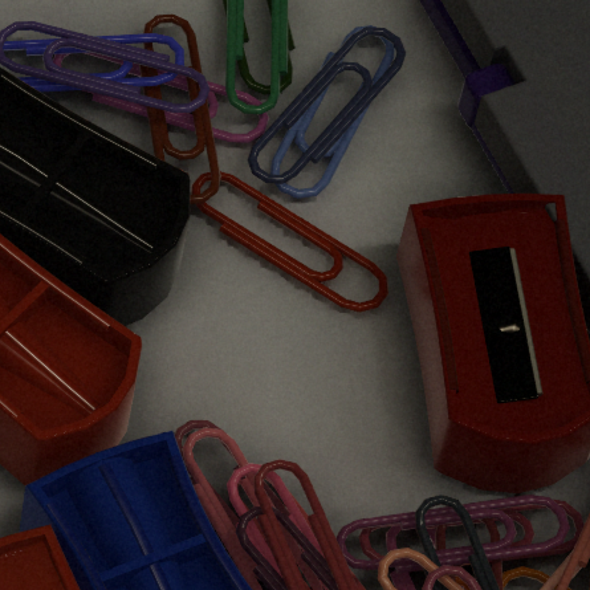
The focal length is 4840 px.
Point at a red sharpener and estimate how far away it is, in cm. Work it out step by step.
Position in the image: (485, 320)
Opposite edges: (477, 195), (529, 490)
Apparent size = sqrt((529 - 477)^2 + (490 - 195)^2) = 300 px
Physical size: about 3.8 cm
Depth = focal length * physical size / apparent size = 4840 * 3.8 / 300 = 61.3 cm
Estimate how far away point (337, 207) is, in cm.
62.7
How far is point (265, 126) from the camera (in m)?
0.63
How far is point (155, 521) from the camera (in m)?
0.59
